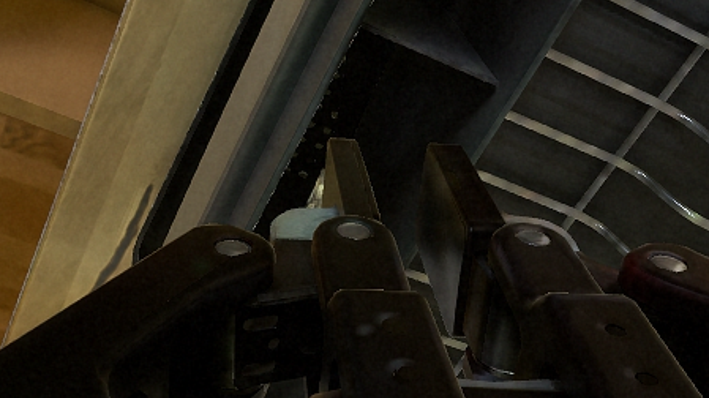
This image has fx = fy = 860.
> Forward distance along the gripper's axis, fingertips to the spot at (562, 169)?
0.20 m
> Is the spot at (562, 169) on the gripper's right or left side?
right
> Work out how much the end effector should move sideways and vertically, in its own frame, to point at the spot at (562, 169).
right 0.12 m / down 0.09 m
